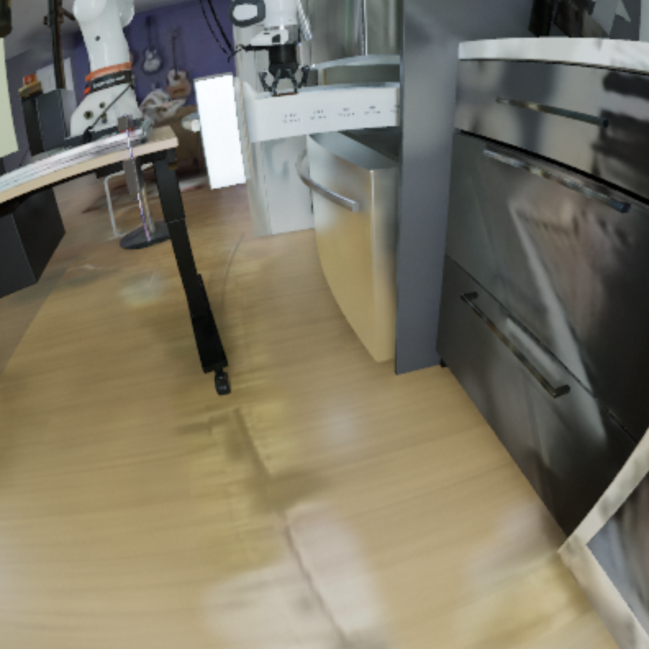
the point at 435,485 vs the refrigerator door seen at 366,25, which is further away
the point at 435,485
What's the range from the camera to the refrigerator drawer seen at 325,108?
758 millimetres
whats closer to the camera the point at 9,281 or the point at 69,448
the point at 9,281
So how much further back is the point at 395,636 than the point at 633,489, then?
169 millimetres
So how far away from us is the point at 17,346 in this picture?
1482 millimetres
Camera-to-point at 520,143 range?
569 millimetres
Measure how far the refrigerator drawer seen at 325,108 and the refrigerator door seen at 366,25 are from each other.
202 millimetres
